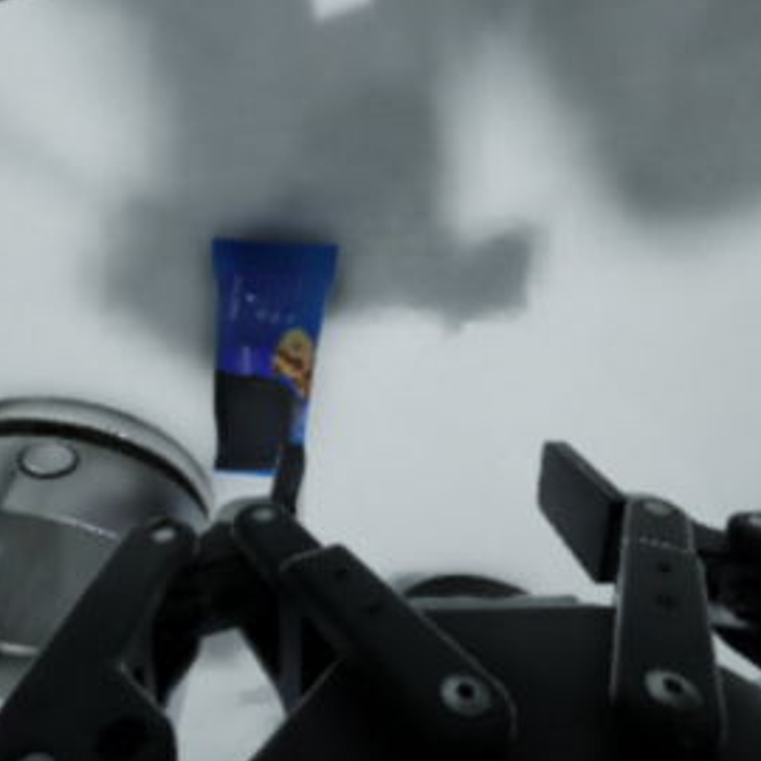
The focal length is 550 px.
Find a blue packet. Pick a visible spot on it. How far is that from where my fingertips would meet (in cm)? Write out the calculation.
Where the fingertips would meet: pixel (420, 463), depth ~ 16.9 cm
Blue packet: pixel (263, 418), depth ~ 26.1 cm
Forward = object depth - fingertip depth = 26.1 - 16.9 = 9.2 cm
Right of the fingertips ~ -6.1 cm
Down from the fingertips ~ -0.1 cm
Total distance = sqrt(forward**2 + right**2 + down**2) = sqrt(9.2**2 + (-6.1)**2 + (-0.1)**2) = 11.0 cm
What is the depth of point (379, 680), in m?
0.070
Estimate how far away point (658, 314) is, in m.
0.261
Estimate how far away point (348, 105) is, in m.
0.198
